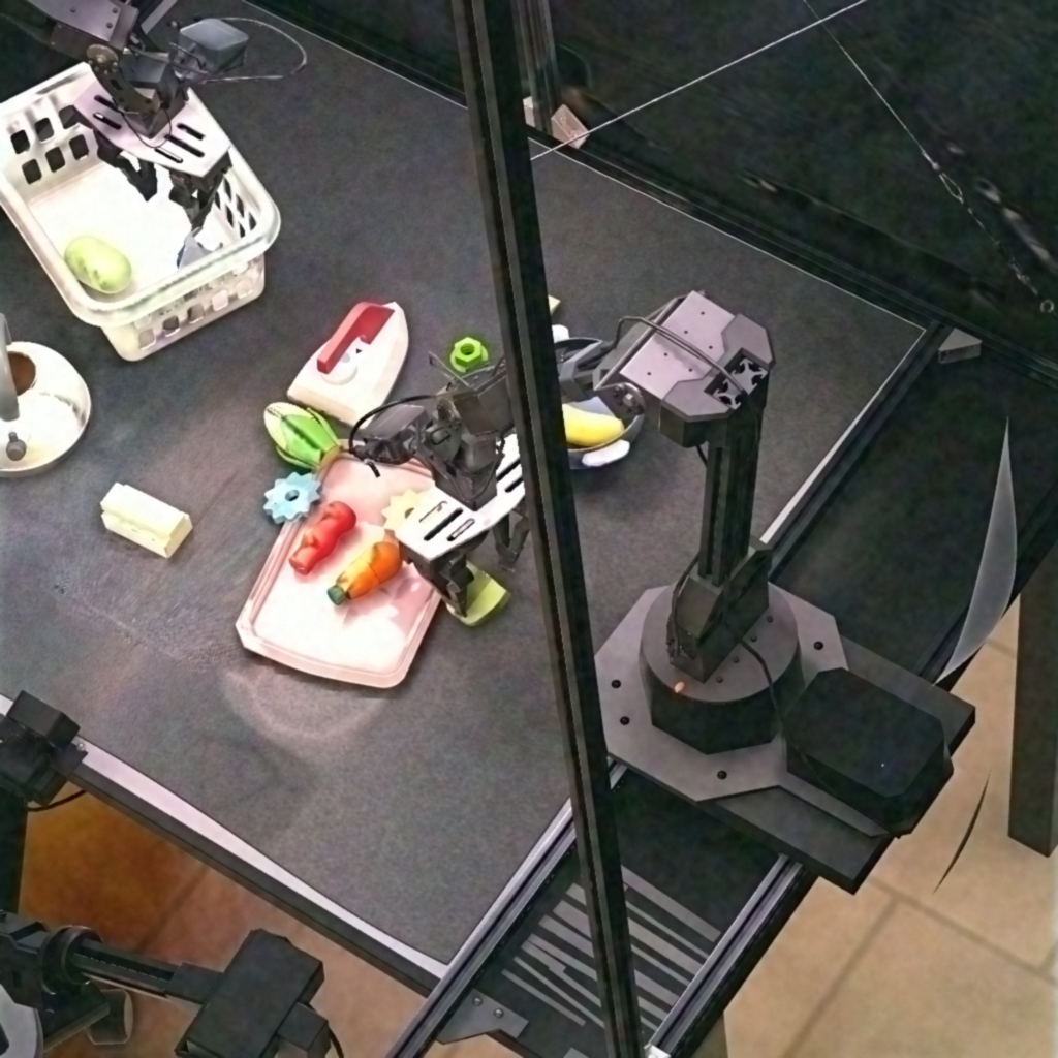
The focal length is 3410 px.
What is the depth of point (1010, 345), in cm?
294.7
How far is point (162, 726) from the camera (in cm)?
283.4
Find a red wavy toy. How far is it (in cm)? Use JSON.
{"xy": [319, 547], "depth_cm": 288.6}
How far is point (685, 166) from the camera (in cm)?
307.1
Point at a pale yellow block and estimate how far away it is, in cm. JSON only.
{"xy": [164, 525], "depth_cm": 290.5}
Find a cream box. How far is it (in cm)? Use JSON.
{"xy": [144, 537], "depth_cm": 291.7}
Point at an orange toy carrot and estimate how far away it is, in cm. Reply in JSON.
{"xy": [369, 564], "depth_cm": 286.3}
